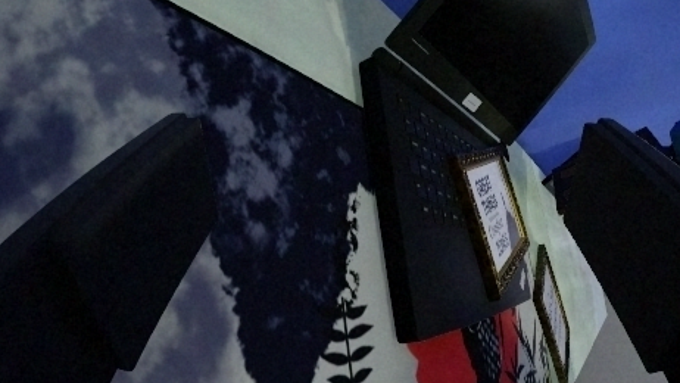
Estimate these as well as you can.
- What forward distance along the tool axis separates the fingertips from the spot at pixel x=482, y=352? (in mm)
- That'd be 192mm.
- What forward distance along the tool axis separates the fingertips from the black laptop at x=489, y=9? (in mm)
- That'd be 332mm.
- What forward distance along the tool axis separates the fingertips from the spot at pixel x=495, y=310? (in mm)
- That'd be 224mm.
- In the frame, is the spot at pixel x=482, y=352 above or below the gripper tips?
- The spot at pixel x=482, y=352 appears below the gripper tips in the frame.
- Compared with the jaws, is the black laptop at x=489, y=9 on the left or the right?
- My answer: right.
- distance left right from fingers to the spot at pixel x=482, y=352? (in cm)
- That's 9.3cm right.
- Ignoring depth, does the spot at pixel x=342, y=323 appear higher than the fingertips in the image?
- No.
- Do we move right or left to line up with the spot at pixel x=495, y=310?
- Hmm, right.
